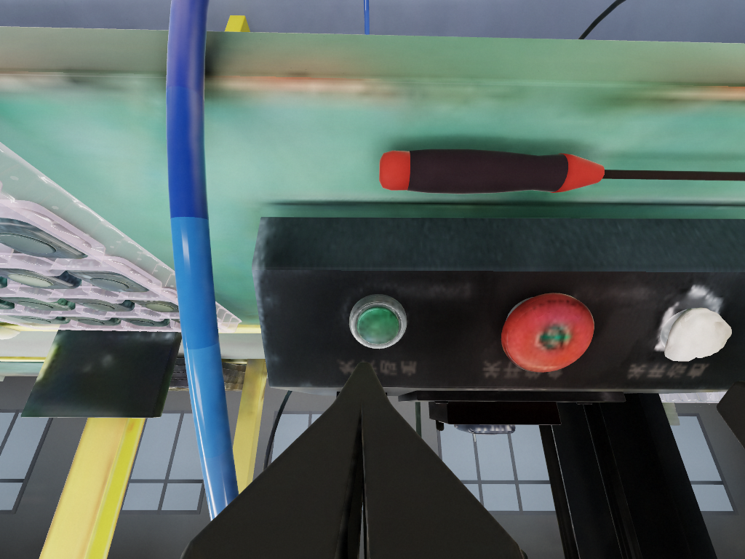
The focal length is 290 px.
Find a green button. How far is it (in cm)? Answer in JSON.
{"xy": [372, 324], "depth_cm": 13.8}
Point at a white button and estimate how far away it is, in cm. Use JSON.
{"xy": [702, 328], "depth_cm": 13.4}
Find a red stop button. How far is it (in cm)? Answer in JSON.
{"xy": [559, 323], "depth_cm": 12.7}
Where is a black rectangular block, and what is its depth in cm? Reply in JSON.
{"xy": [117, 364], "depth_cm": 34.8}
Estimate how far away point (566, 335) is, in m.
0.129
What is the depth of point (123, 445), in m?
0.346
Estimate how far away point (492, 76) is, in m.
0.094
